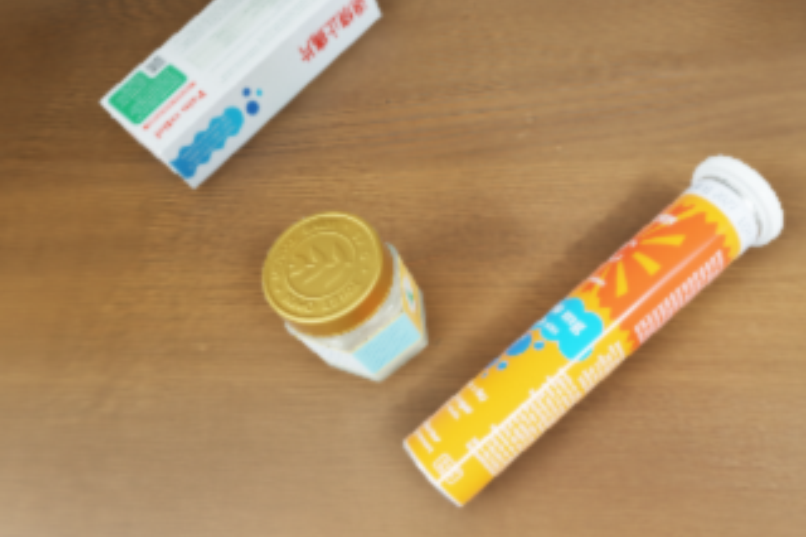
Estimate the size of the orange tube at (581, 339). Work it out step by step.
Real size ~ 13.1 cm
Edge pixels: (426, 478), (745, 195)
Apparent size = sqrt((745 - 426)**2 + (478 - 195)**2) = 426 px
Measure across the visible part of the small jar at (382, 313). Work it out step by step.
Real size ~ 4.2 cm
Edge pixels: (325, 359), (417, 285)
Apparent size = sqrt((417 - 325)**2 + (359 - 285)**2) = 118 px
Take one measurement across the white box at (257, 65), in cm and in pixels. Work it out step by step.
Real size ~ 5.6 cm
Edge pixels: (205, 7), (289, 100)
Apparent size = sqrt((289 - 205)**2 + (100 - 7)**2) = 125 px
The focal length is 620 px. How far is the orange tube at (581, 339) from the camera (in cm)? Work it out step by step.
Depth = focal length * real size / apparent size = 620 * 13.1 / 426 = 19.1 cm
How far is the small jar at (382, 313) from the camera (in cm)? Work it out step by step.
Depth = focal length * real size / apparent size = 620 * 4.2 / 118 = 22.1 cm
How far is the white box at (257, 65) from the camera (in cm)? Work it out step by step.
Depth = focal length * real size / apparent size = 620 * 5.6 / 125 = 27.8 cm
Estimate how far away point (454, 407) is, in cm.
19.0
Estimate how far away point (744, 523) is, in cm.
18.8
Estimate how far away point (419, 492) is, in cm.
20.9
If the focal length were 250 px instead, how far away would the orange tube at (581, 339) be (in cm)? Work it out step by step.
Depth = focal length * real size / apparent size = 250 * 13.1 / 426 = 7.7 cm
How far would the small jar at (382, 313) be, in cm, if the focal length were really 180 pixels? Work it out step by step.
Depth = focal length * real size / apparent size = 180 * 4.2 / 118 = 6.4 cm
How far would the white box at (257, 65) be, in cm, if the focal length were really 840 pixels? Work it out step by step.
Depth = focal length * real size / apparent size = 840 * 5.6 / 125 = 37.6 cm
